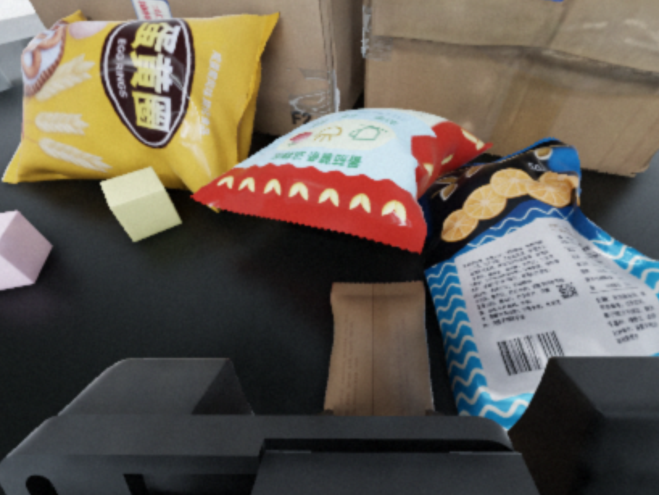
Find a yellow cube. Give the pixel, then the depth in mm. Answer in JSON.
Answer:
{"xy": [144, 200], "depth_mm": 231}

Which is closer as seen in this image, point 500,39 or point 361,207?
point 361,207

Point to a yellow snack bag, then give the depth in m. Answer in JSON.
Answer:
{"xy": [79, 115], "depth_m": 0.242}

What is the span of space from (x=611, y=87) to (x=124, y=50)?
370mm

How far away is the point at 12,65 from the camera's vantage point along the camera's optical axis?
0.512 m

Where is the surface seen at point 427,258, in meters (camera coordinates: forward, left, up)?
(0.210, -0.070, -0.007)

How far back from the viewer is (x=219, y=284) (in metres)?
0.219

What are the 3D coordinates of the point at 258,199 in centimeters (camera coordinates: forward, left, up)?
(20.0, 4.1, 3.1)

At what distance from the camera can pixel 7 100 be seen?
16.62 inches

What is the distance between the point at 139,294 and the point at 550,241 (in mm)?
249

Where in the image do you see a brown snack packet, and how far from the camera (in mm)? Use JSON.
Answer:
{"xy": [379, 336], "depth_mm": 164}

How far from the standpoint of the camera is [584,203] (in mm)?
255

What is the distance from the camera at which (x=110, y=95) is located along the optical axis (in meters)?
0.235

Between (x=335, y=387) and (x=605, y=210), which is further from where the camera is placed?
(x=605, y=210)

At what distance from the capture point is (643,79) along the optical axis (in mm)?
214

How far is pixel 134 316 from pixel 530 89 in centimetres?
34.5

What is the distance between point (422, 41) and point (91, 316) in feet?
1.038

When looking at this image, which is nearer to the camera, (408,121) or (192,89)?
(408,121)

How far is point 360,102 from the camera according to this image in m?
0.404

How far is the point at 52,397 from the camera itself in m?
0.178
